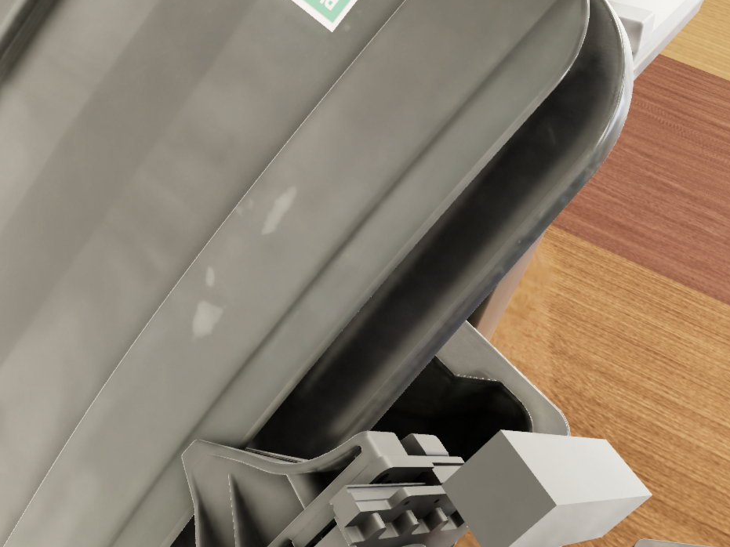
the spot at (318, 247) distance from lens (mm) ... 320
nearer of the spot at (56, 336) and the spot at (455, 444) ... spot at (56, 336)
the spot at (49, 544) z-depth (mm) ... 385
viewer distance to the spot at (326, 490) (mm) ... 257
depth to the spot at (344, 38) (mm) ... 358
measured distance the spot at (19, 422) to the spot at (326, 490) (mm) ... 259
